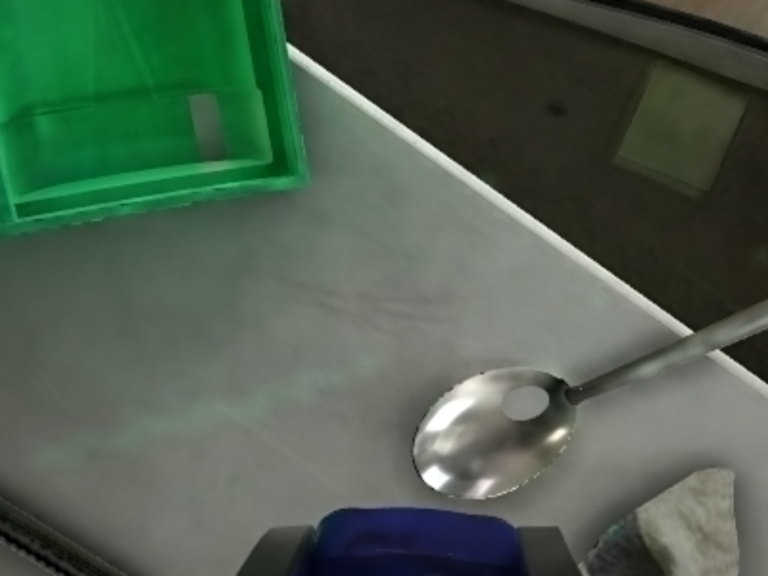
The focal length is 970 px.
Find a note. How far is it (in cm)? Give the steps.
Location: (688, 131)
Edges: (663, 172), (704, 77)
Apparent size = sqrt((704 - 663)^2 + (172 - 77)^2) = 103 px
True size ≈ 4.8 cm
Depth = focal length * true size / apparent size = 970 * 4.8 / 103 = 45.2 cm
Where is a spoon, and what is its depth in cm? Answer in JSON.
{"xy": [463, 459], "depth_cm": 27.7}
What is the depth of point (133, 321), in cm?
27.6
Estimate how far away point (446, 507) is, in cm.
28.7
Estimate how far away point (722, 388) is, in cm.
27.8
